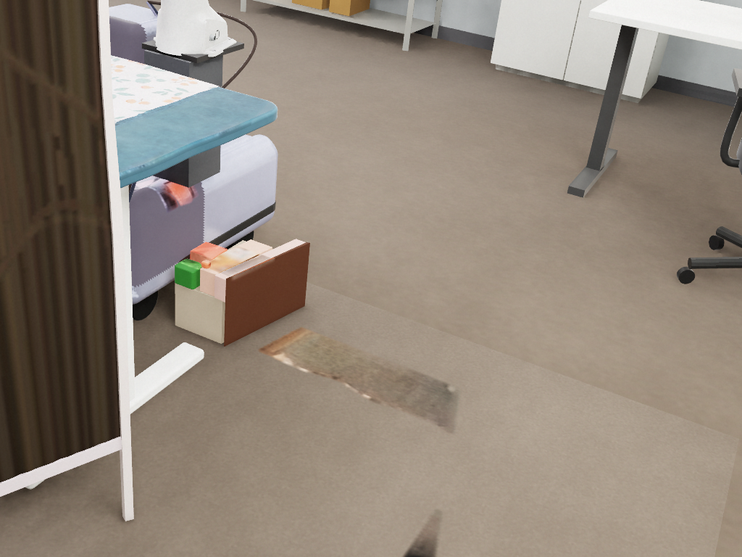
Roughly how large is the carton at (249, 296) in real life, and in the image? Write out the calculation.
True span ≈ 39.9 cm
Edge pixels: (175, 324), (307, 275)
Apparent span = √((307 − 175)² + (324 − 275)²) = 141 px
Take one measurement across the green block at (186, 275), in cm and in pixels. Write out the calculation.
True span ≈ 7.9 cm
Edge pixels: (185, 287), (189, 259)
Apparent span = √((189 − 185)² + (287 − 259)²) = 28 px
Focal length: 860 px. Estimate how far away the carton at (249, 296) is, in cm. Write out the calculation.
Distance from the camera = focal length × true span / apparent span = 860 × 39.9 / 141 = 243.4 cm
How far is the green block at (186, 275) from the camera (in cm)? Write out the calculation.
Distance from the camera = focal length × true span / apparent span = 860 × 7.9 / 28 = 242.6 cm
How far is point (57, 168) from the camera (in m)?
1.335
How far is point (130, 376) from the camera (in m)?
2.020
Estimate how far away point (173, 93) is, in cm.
189.3
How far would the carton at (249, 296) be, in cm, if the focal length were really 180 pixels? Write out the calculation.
Distance from the camera = focal length × true span / apparent span = 180 × 39.9 / 141 = 50.9 cm
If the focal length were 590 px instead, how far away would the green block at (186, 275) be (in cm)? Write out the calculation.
Distance from the camera = focal length × true span / apparent span = 590 × 7.9 / 28 = 166.5 cm
